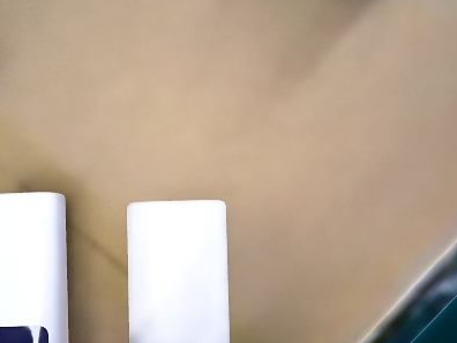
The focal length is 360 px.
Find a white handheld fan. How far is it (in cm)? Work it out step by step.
Pixel: (175, 325)
Edge pixels: (129, 305), (228, 303)
Size in the image = √((228 - 129)² + (305 - 303)²) = 99 px
Real size ≈ 3.6 cm
Distance from the camera = focal length · real size / size in the image = 360 · 3.6 / 99 = 13.1 cm
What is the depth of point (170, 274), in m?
0.128
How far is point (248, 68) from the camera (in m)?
0.201
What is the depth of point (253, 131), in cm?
20.4
